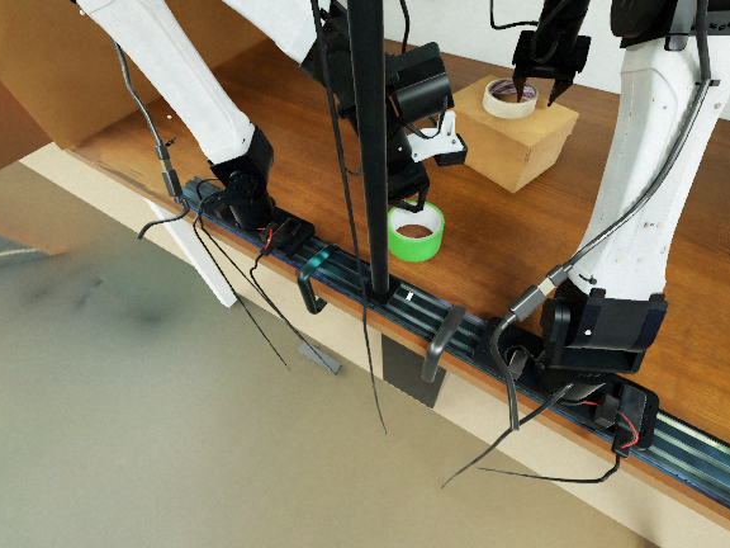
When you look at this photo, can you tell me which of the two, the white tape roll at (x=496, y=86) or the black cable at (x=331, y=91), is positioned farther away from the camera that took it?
white tape roll

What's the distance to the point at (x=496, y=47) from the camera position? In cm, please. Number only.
90.7

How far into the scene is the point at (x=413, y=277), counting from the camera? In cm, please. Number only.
55.3

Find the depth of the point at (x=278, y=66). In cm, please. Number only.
98.9

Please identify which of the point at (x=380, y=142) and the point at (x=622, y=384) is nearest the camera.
point at (x=380, y=142)

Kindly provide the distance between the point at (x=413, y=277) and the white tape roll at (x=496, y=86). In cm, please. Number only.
39.3

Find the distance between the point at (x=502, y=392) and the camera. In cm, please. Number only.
44.3

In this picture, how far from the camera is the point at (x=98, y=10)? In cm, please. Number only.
33.5

